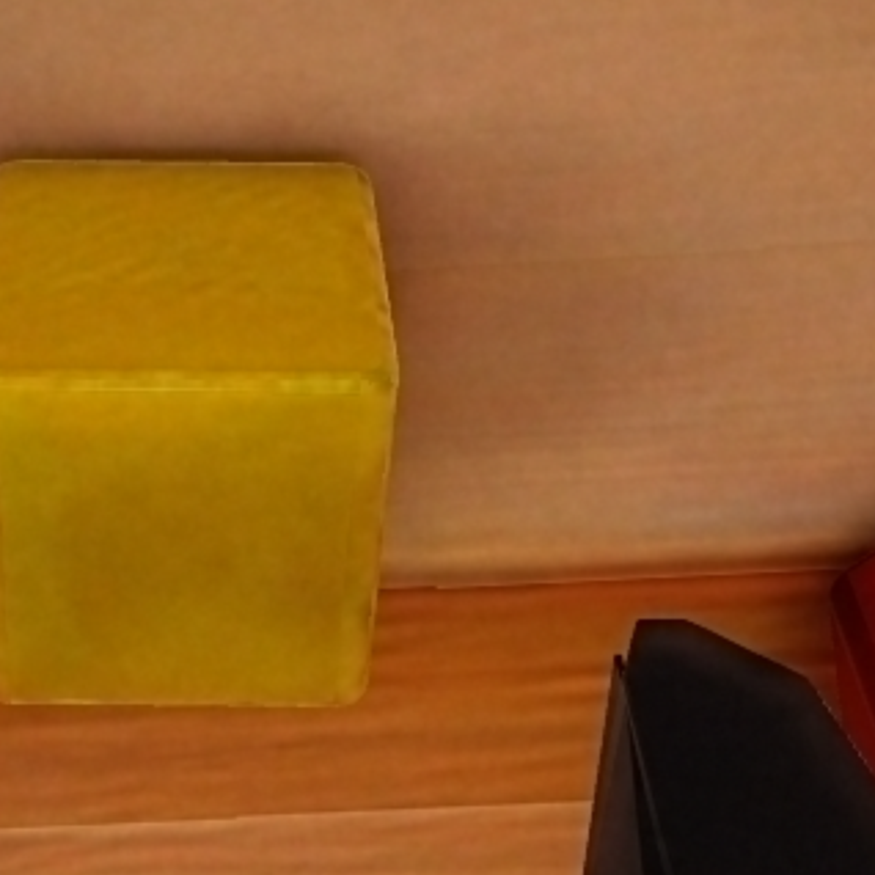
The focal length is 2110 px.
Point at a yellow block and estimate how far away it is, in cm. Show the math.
Position in the image: (249, 293)
Opposite edges: (173, 704), (179, 162)
Size in the image = sqrt((179 - 173)^2 + (704 - 162)^2) = 542 px
True size ≈ 4.0 cm
Distance = focal length * true size / size in the image = 2110 * 4.0 / 542 = 15.6 cm
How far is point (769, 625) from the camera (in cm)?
18.8
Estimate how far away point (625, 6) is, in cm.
15.1
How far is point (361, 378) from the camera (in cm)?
13.6
